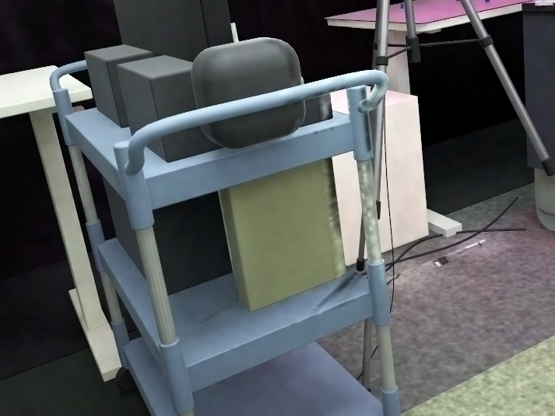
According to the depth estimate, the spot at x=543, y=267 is 1.95 metres from the camera.
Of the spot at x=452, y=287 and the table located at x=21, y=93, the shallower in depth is the table located at x=21, y=93.
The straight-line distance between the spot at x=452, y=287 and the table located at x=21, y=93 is 1.29 metres.
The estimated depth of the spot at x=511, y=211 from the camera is 2.35 metres.
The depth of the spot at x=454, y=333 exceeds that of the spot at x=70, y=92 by 0.23 metres.
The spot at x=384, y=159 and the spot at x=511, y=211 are 0.59 metres apart.
